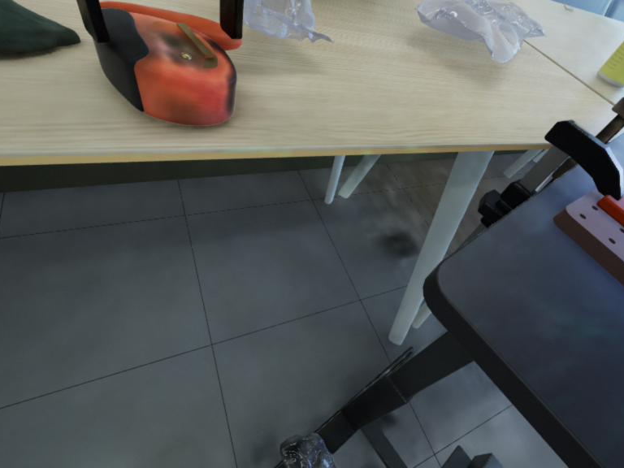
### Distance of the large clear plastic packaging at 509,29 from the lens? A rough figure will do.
about 0.56 m

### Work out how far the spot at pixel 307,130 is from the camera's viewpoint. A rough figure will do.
about 0.28 m

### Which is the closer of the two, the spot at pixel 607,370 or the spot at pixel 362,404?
the spot at pixel 607,370

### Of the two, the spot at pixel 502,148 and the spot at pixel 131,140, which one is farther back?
the spot at pixel 502,148

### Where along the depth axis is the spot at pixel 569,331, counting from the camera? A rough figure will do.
about 0.17 m

